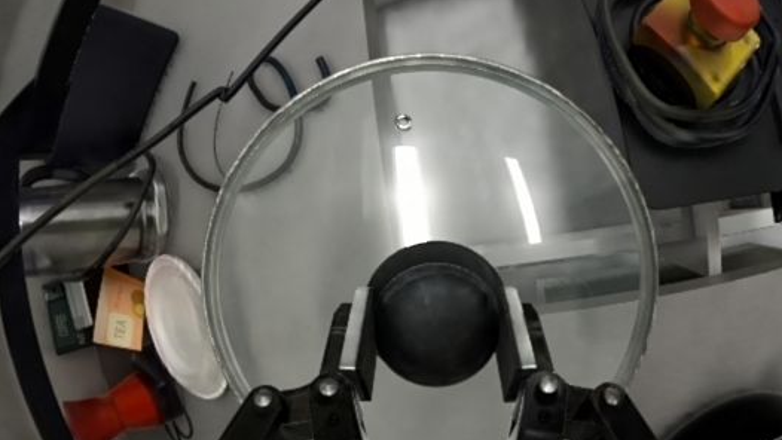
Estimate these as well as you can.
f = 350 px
what depth is the emergency stop button at
Give it in cm. A rough figure will do. Format: JSON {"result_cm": 14}
Exercise: find the lateral displacement from the fingertips to the emergency stop button. Give it in cm. A rough figure will do. Format: JSON Positive means right. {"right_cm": 18}
